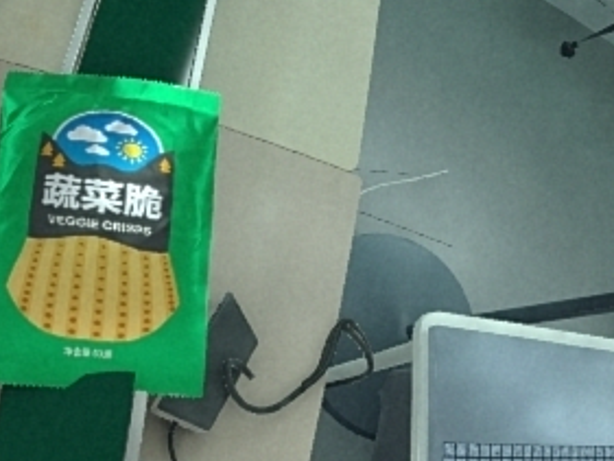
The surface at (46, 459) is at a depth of 0.34 m.
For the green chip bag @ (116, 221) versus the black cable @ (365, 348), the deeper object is the black cable.
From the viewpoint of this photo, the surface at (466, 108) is 1.79 m away.
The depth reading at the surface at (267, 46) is 0.60 m.
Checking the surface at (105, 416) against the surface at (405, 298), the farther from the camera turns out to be the surface at (405, 298).
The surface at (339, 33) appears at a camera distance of 0.64 m.
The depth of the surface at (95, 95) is 0.42 m.
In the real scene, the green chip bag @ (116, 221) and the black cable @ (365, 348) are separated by 0.25 m, point to point.
